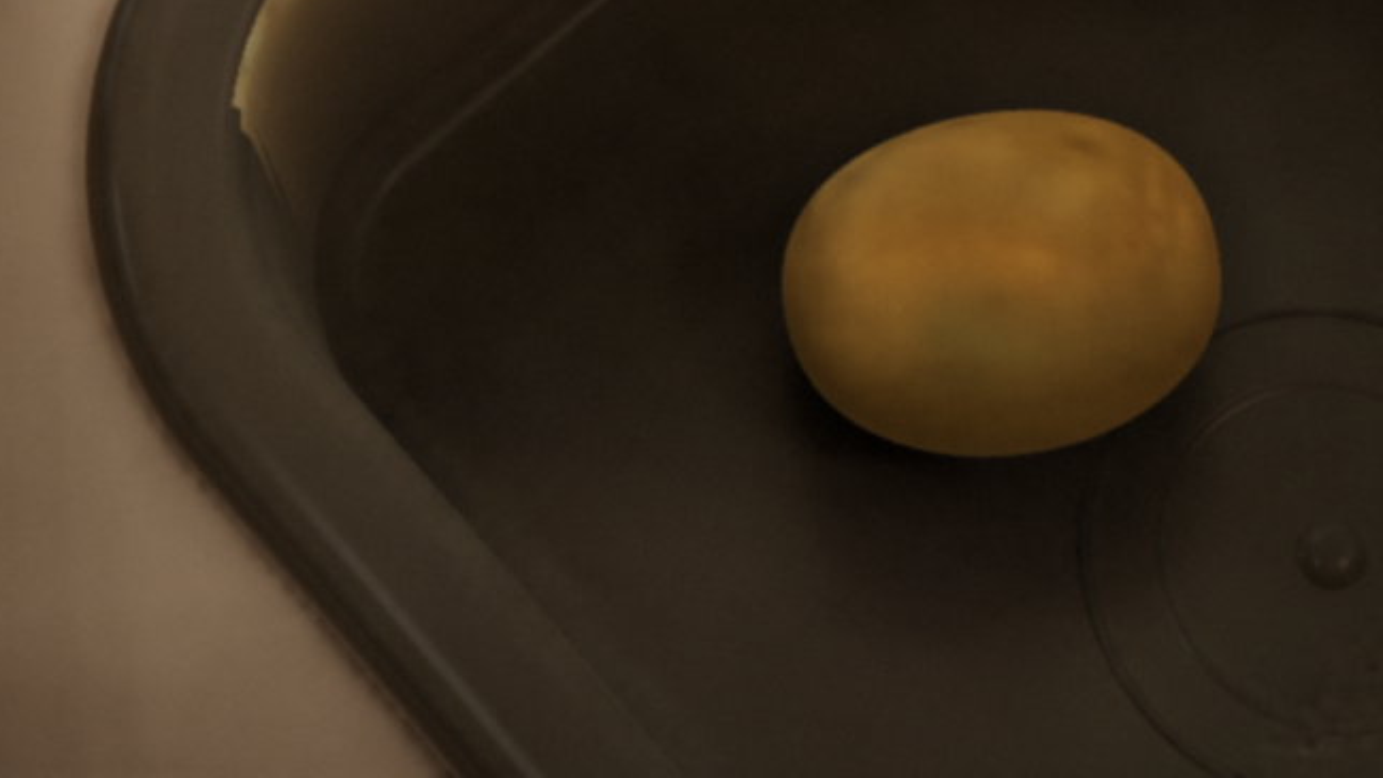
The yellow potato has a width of 0.046 m.
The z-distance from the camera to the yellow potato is 0.294 m.
